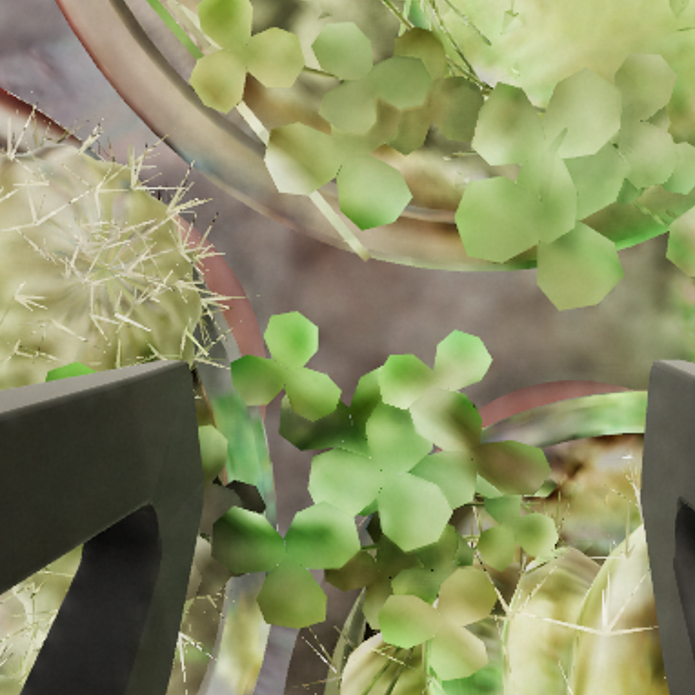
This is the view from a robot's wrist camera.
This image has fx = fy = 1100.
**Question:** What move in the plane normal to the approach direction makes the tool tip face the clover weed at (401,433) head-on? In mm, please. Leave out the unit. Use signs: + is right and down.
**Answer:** (-2, 4)

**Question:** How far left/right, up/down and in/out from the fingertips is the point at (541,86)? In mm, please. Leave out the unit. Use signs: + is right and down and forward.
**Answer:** (14, -20, 52)

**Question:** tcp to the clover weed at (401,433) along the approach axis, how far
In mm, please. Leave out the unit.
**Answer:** 7

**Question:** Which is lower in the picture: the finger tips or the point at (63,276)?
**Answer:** the finger tips

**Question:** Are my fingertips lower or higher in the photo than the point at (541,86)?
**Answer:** lower

